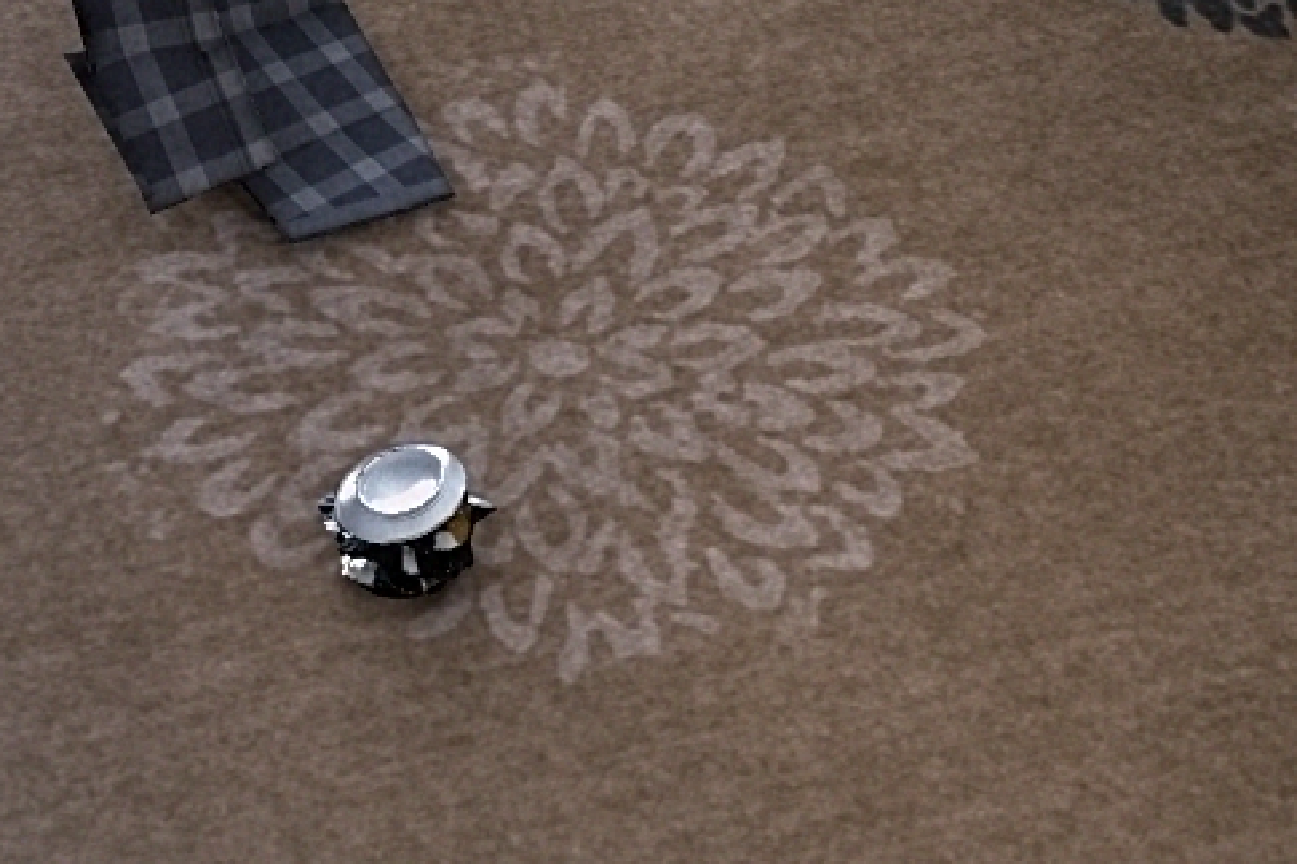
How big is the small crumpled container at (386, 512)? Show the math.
Actual size ≈ 7.8 cm
Opposite edges: (344, 572), (464, 473)
Size in the image = sqrt((464 - 344)^2 + (572 - 473)^2) = 156 px
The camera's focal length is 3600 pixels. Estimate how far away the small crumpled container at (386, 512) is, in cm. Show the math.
Depth = focal length * actual size / size in the image = 3600 * 7.8 / 156 = 180.0 cm
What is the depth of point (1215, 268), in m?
1.962
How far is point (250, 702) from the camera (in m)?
1.688
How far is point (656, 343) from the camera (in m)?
1.877
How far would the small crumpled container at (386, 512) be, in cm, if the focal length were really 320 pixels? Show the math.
Depth = focal length * actual size / size in the image = 320 * 7.8 / 156 = 16.0 cm
